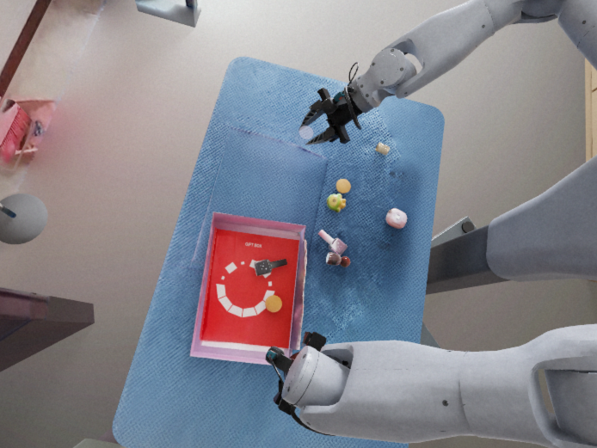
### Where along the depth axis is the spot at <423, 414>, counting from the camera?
15.9 in

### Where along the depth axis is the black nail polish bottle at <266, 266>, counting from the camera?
36.8 in

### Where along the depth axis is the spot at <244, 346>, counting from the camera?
35.3 in

